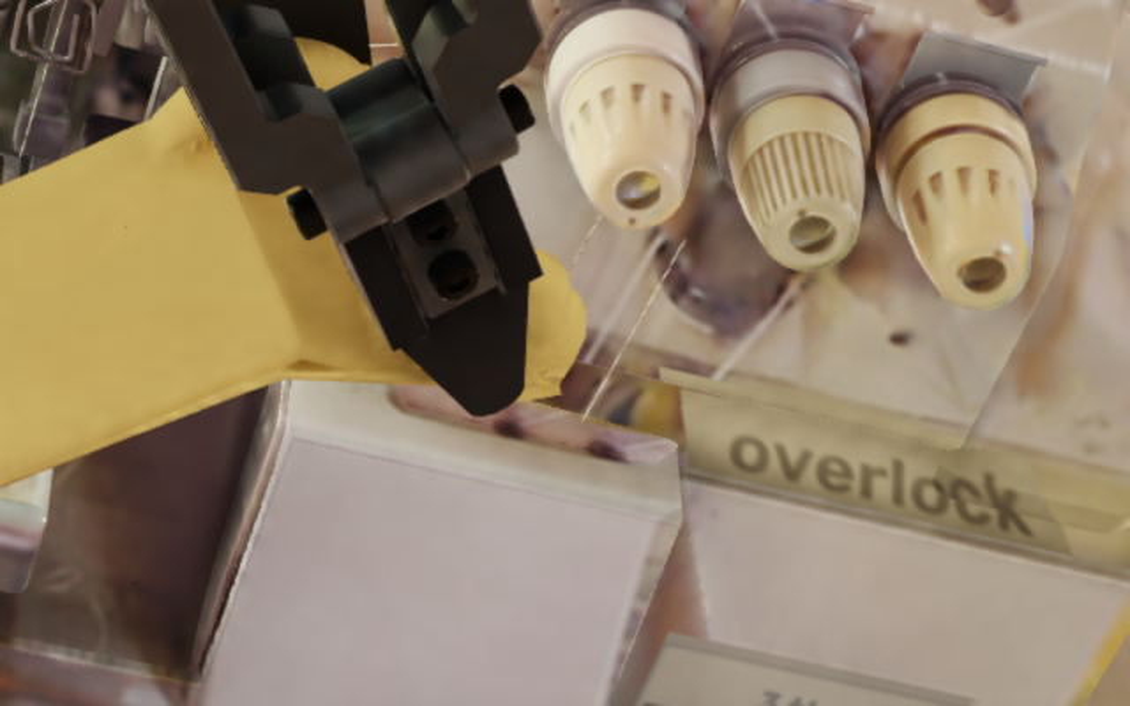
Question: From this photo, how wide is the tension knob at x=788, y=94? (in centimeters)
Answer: 2.5 cm.

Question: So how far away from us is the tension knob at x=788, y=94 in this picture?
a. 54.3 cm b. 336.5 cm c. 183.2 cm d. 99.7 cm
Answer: a. 54.3 cm

